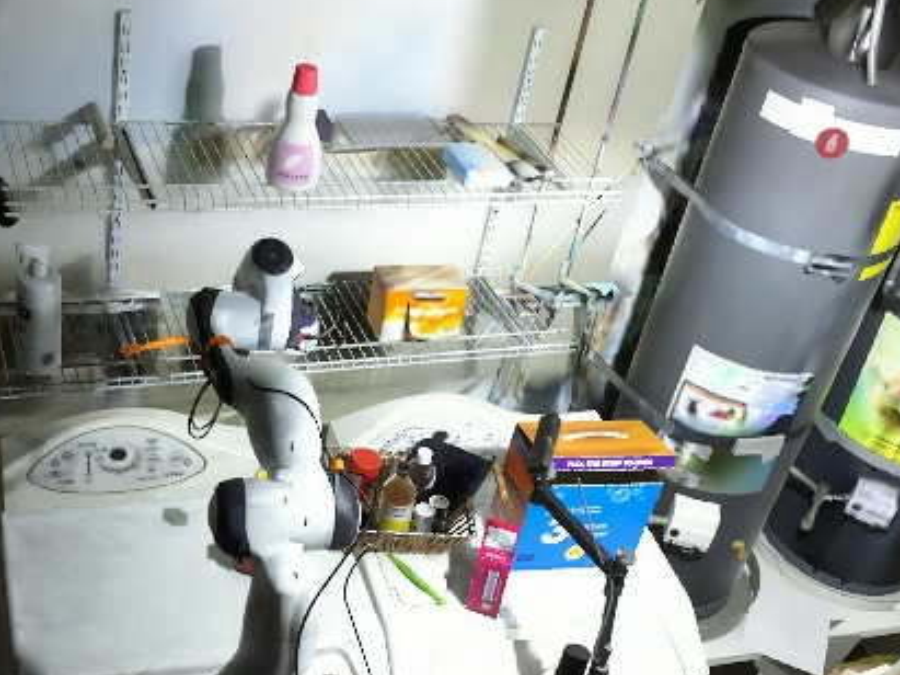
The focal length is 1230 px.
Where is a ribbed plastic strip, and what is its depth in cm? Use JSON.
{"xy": [97, 301], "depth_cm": 249.2}
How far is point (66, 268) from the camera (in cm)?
253.9
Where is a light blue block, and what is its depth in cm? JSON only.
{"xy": [491, 167], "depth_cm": 240.9}
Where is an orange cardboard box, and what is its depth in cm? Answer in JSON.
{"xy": [412, 314], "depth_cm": 255.0}
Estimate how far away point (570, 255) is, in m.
3.00
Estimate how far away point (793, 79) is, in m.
2.42
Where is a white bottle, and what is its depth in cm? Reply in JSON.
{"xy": [29, 338], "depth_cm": 226.0}
